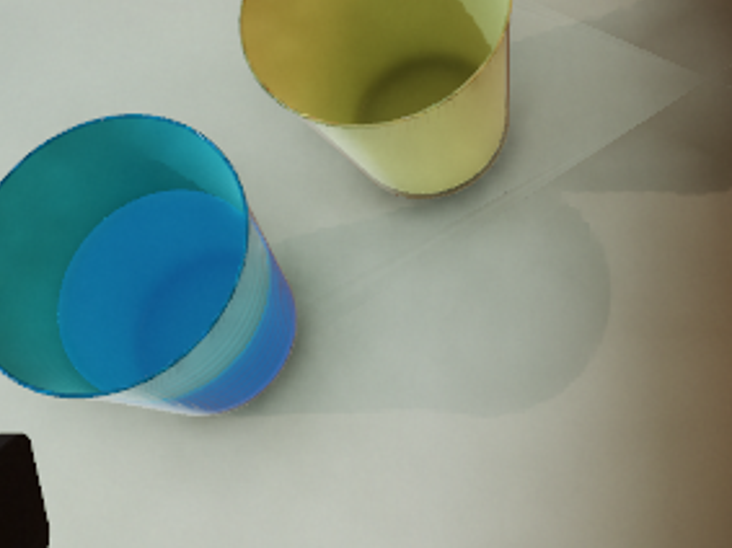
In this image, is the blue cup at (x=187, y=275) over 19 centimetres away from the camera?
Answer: Yes
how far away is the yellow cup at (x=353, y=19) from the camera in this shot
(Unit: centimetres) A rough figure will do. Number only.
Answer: 36
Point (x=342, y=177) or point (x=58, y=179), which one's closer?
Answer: point (x=58, y=179)
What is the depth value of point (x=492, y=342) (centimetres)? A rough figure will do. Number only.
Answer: 35
